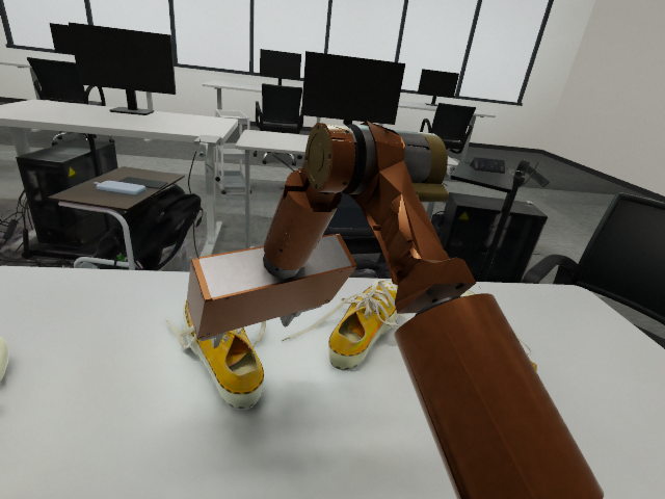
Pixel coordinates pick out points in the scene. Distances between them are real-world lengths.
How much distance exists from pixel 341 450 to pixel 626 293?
1571 millimetres

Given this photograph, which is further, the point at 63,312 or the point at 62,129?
the point at 62,129

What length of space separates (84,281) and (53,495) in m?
0.431

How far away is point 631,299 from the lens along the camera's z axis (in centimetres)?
149.8

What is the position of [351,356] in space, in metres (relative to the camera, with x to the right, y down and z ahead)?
(0.029, 0.163, 0.570)

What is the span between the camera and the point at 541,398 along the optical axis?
0.539 ft

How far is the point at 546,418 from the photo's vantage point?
6.24 inches

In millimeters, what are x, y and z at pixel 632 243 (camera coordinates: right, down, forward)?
(1186, -23, 1471)

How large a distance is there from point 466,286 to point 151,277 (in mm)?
709

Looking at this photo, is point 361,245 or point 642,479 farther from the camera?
point 361,245

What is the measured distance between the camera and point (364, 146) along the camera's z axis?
0.798 feet

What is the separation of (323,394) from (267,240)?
1.038 feet

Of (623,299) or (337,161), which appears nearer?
(337,161)

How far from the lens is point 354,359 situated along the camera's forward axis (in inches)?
22.73

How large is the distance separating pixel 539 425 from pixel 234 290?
241 millimetres

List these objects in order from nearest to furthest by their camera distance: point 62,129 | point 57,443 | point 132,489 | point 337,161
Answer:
point 337,161 < point 132,489 < point 57,443 < point 62,129

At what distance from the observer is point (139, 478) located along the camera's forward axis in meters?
0.412

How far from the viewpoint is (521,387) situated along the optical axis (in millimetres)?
163

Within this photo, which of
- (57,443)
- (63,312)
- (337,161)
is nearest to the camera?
(337,161)

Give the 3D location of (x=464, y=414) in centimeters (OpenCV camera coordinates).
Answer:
(5.8, 7.3, 16.4)

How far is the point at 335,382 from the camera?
0.566m

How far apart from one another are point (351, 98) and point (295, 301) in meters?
1.897

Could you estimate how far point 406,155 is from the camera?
0.256 meters
